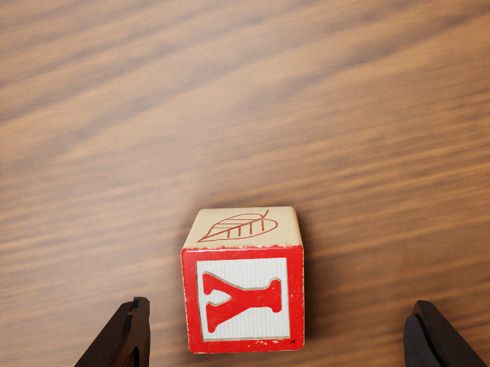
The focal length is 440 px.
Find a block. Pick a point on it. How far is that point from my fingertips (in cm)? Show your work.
Where the fingertips would meet: at (277, 316), depth ≈ 11.6 cm
Block: at (226, 306), depth ≈ 10.9 cm
Forward = object depth − fingertip depth = 10.9 − 11.6 = -0.7 cm
Right of the fingertips ≈ -1.3 cm
Down from the fingertips ≈ -0.5 cm
Straight-line distance = √(forward² + right² + down²) = √((-0.7)² + (-1.3)² + (-0.5)²) = 1.6 cm
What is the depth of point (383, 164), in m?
0.132
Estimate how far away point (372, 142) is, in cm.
13.0
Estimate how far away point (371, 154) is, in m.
0.131
